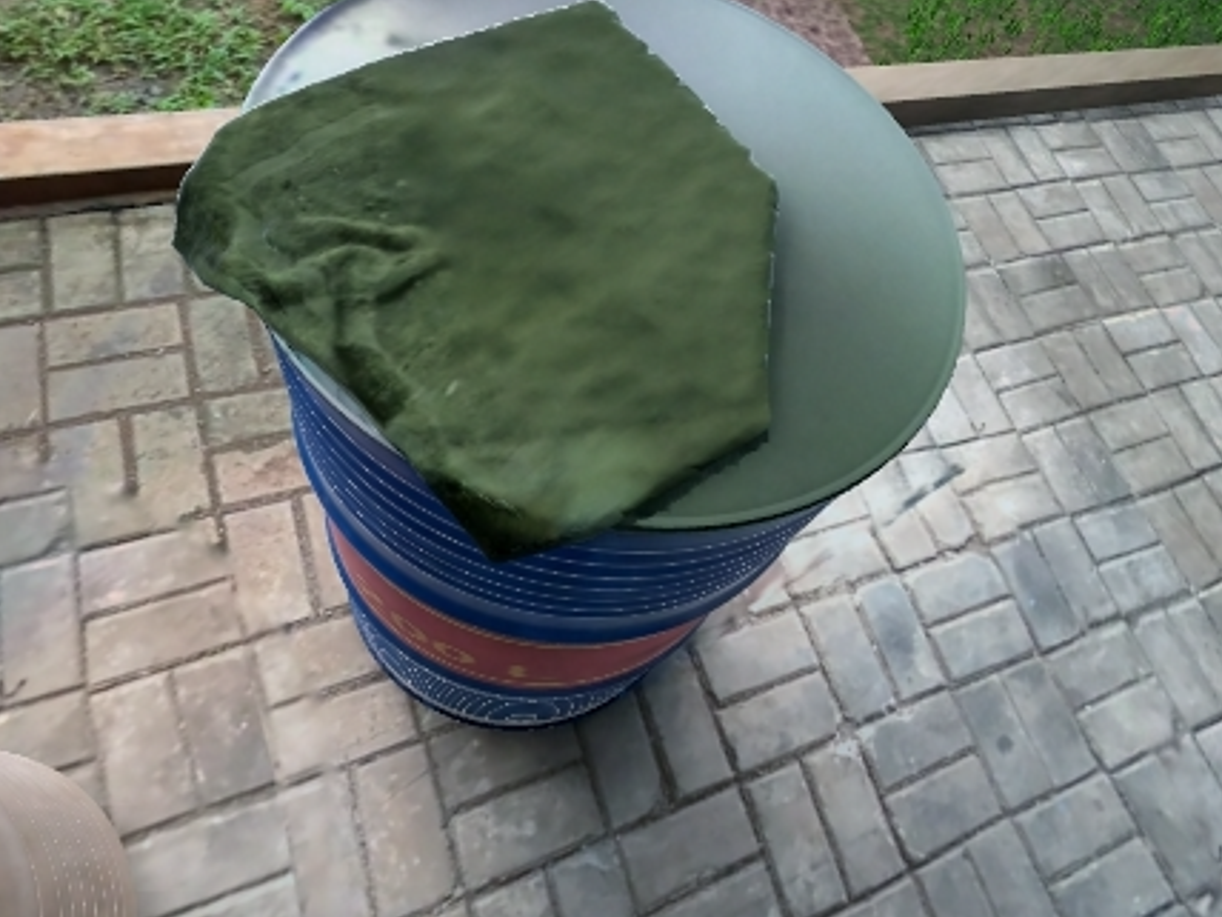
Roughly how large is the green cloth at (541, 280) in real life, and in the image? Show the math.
Physical size: about 38.6 cm
Opposite edges: (335, 74), (720, 459)
Apparent size = sqrt((720 - 335)^2 + (459 - 74)^2) = 544 px
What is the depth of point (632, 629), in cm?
71.8
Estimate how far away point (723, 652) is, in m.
1.342
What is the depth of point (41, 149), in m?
1.348
